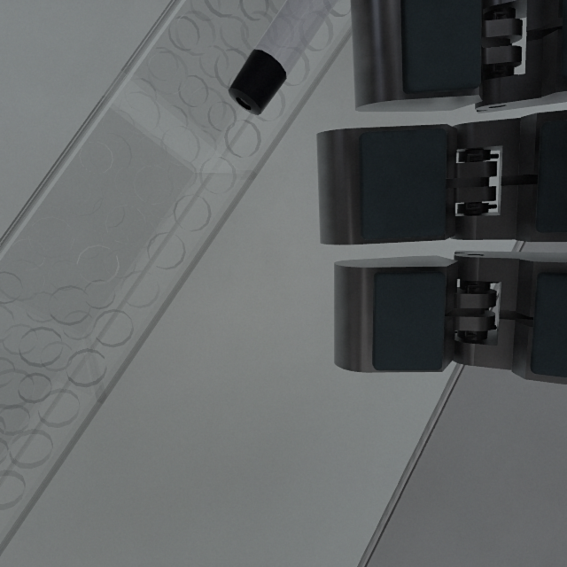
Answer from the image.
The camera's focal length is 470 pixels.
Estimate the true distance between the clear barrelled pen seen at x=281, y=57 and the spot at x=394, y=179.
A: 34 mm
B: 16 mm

A

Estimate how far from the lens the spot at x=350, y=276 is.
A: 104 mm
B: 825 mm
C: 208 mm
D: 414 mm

A

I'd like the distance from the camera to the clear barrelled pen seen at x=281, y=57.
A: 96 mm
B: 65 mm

A

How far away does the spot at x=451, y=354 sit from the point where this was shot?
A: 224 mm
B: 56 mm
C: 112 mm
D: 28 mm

C

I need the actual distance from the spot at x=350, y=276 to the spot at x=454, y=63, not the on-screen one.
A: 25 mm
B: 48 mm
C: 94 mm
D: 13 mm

B

